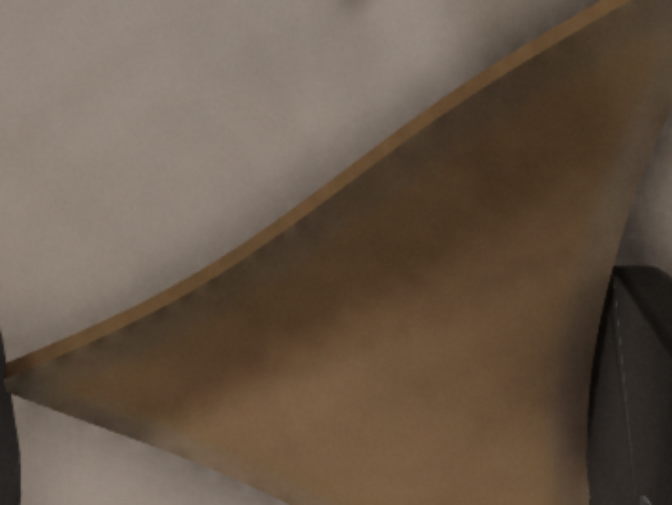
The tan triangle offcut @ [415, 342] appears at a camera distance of 9 cm.
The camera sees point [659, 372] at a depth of 8 cm.
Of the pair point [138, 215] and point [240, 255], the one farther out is point [138, 215].
